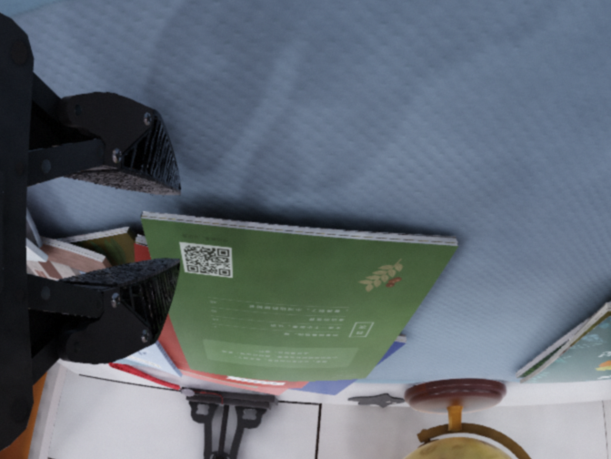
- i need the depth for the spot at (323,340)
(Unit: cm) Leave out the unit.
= 30.9
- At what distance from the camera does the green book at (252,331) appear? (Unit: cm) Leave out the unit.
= 29.7
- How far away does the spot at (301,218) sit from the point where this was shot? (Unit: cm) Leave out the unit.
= 23.1
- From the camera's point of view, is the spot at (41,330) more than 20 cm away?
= No
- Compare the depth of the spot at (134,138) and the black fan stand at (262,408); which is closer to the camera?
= spot at (134,138)
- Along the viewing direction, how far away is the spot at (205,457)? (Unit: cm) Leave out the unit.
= 59.2
